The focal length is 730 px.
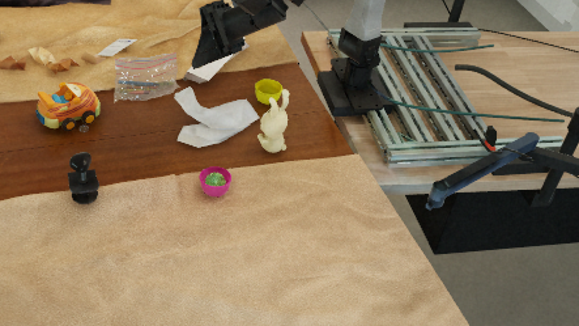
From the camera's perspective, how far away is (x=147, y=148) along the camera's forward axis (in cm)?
143.7

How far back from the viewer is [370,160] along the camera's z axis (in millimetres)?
1557

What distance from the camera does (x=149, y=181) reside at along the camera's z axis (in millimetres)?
1320

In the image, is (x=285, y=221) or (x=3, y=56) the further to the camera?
(x=3, y=56)

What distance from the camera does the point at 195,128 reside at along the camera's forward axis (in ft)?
4.910

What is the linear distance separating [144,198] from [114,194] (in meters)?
0.054

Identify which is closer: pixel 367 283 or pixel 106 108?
pixel 367 283

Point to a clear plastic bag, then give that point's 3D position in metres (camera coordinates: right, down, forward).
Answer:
[128, 81], at (-0.340, -0.172, 1.539)

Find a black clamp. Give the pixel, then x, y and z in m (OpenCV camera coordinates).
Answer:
(79, 181), at (-0.360, 0.031, 1.237)

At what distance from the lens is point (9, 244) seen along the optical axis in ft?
3.946

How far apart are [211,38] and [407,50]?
0.633m

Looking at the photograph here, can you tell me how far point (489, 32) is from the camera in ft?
6.741

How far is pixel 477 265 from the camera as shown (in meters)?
2.339

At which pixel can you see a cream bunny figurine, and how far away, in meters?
(268,121), 1.409 meters

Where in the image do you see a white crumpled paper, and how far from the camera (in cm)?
(230, 123), 150.6 cm

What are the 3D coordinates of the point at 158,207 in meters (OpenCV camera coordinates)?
(-0.235, 0.080, 1.305)

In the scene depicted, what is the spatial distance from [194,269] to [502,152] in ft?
1.847

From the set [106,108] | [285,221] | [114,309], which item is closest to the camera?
[114,309]

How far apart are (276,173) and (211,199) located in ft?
0.499

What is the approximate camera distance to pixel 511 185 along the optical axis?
1578mm

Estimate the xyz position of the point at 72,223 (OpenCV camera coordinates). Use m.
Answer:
(-0.375, 0.104, 1.245)
